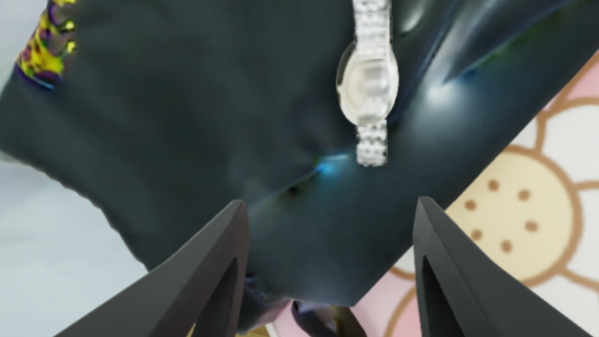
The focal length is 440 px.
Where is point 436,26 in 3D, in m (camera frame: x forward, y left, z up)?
(0.171, -0.054, 0.056)

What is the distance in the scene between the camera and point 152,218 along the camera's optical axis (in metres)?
0.224

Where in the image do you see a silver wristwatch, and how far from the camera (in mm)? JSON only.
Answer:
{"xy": [363, 58], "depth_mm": 169}

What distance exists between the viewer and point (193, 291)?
0.267ft

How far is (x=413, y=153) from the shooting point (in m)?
0.185

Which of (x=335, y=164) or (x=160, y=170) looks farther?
(x=160, y=170)

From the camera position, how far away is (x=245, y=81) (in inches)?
7.70

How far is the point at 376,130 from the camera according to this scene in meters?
0.180

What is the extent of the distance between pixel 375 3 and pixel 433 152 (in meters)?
0.065

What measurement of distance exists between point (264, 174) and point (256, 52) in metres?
0.055

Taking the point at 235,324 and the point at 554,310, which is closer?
the point at 554,310

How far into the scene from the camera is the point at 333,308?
0.738ft

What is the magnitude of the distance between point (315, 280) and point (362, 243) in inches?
1.26

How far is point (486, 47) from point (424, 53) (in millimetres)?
23

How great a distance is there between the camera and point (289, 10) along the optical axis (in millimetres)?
182

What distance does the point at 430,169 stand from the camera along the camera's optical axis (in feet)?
0.603

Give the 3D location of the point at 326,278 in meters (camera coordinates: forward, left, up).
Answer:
(0.211, -0.013, -0.052)

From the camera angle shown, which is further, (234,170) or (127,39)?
(234,170)
